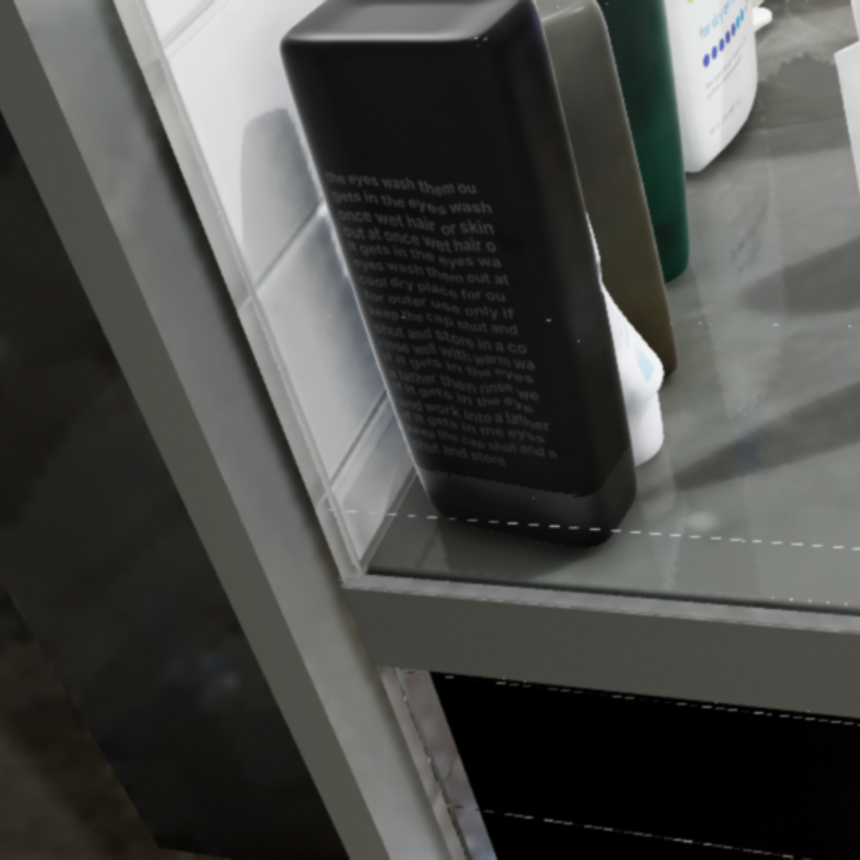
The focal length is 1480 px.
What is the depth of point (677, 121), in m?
0.529
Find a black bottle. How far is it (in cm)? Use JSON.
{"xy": [468, 178], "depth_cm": 38.2}
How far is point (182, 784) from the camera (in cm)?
155.3
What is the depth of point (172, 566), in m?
1.305
